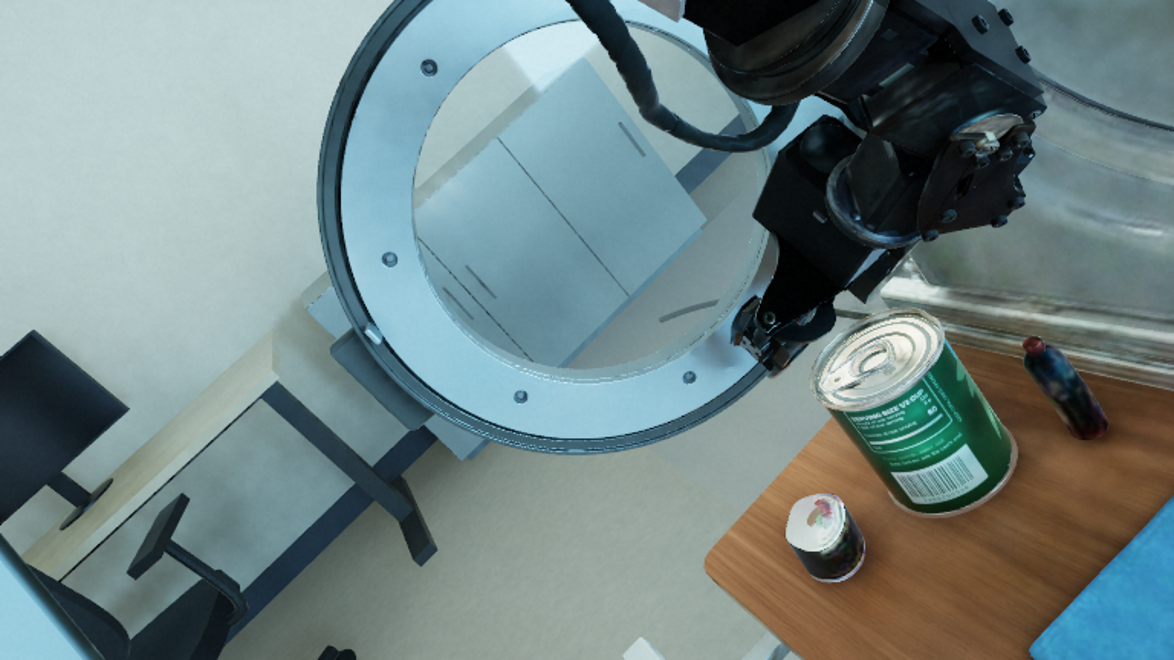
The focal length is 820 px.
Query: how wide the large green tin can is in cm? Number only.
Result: 6.3
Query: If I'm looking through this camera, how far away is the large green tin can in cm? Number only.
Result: 38.4
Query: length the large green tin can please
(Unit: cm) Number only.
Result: 10.6
